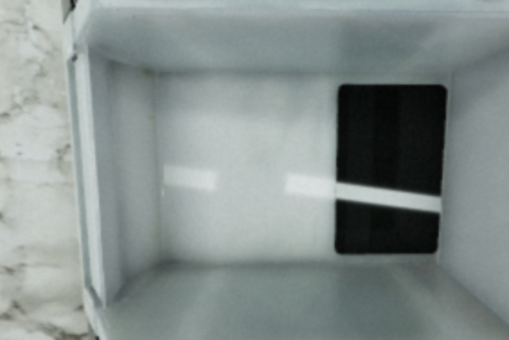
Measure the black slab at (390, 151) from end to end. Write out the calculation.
Physical size ≈ 8.6 cm
Opposite edges: (389, 253), (392, 84)
Size in the image = √((392 - 389)² + (253 - 84)²) = 169 px
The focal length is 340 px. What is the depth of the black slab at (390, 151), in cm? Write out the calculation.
Distance = focal length × physical size / size in the image = 340 × 8.6 / 169 = 17.3 cm
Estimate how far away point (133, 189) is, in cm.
15.7
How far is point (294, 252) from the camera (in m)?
0.178
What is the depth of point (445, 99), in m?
0.167
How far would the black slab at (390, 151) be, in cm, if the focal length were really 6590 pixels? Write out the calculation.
Distance = focal length × physical size / size in the image = 6590 × 8.6 / 169 = 335.3 cm
